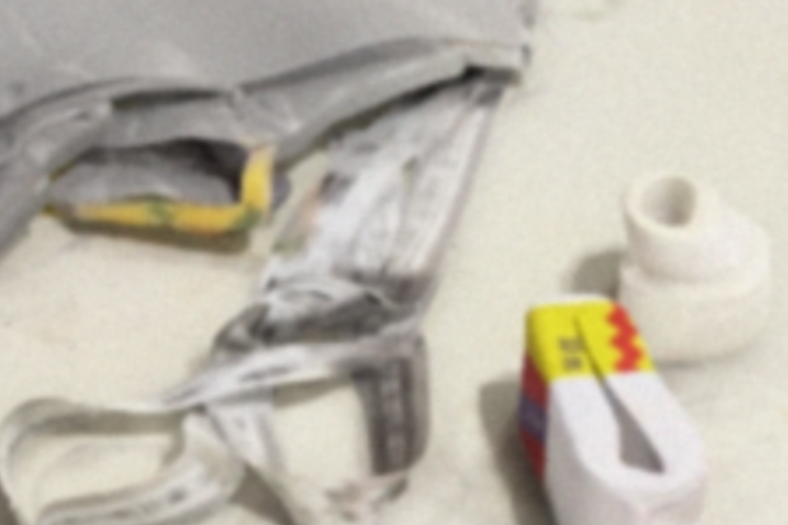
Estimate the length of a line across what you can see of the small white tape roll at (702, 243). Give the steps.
Physical size ≈ 5.3 cm
Edge pixels: (696, 179), (696, 360)
Size in pixels = 360 - 179 = 181 px
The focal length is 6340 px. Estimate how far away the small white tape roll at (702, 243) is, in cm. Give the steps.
Depth = focal length × physical size / size in pixels = 6340 × 5.3 / 181 = 185.6 cm
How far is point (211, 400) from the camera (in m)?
1.830
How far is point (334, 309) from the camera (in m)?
1.849
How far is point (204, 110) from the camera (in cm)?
193.4
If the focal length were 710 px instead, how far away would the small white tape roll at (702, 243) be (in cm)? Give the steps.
Depth = focal length × physical size / size in pixels = 710 × 5.3 / 181 = 20.8 cm
